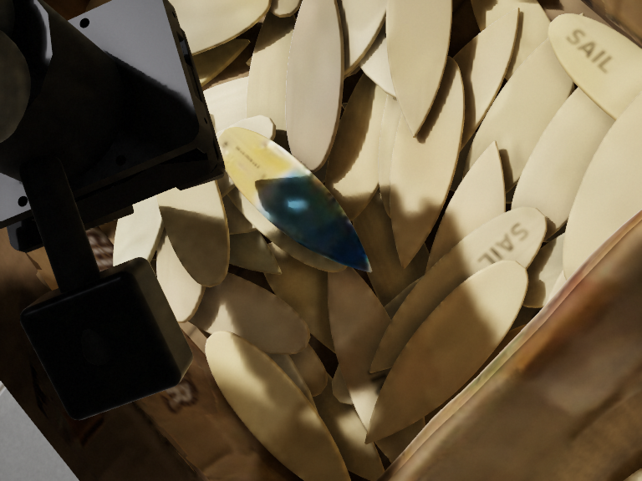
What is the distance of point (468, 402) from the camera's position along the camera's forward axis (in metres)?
0.264

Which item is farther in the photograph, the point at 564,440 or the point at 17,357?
the point at 17,357

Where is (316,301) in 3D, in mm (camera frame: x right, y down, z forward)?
(-2, 31, 389)

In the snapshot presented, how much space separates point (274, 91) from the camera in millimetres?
412

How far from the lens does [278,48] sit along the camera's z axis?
41.6 centimetres

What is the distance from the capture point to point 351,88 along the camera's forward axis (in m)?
0.409

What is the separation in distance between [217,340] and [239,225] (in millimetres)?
61

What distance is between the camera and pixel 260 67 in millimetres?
417

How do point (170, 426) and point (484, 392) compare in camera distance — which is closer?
point (484, 392)

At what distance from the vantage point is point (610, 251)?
0.252m

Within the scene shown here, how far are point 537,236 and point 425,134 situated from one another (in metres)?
0.074

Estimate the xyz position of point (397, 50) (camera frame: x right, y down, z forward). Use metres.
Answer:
(0.038, -0.094, 0.377)

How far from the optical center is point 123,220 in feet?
1.336

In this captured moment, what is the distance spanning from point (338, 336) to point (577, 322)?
5.37 inches

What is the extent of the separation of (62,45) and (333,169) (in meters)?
0.182

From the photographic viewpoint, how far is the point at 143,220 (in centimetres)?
40.0

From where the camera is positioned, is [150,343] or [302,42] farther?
[302,42]
